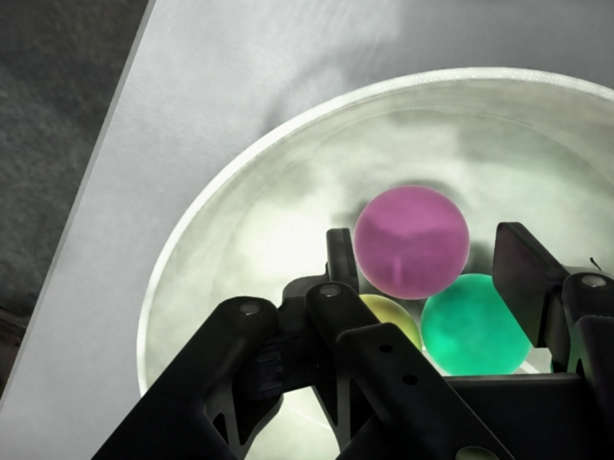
| shallower of pixel (x=576, y=319) and the pink ball seen at (x=416, y=259) | Pixel (x=576, y=319) |
| more distant: pixel (x=327, y=135) or pixel (x=588, y=410) | Pixel (x=327, y=135) |
| pixel (x=522, y=352) z-depth | 18.5 cm |
| depth reading for pixel (x=403, y=214) | 17.0 cm |
| spatial distance pixel (x=576, y=319) to the pink ball seen at (x=416, y=259) | 6.2 cm |
| lens-to-pixel (x=195, y=339) distance | 10.8 cm |
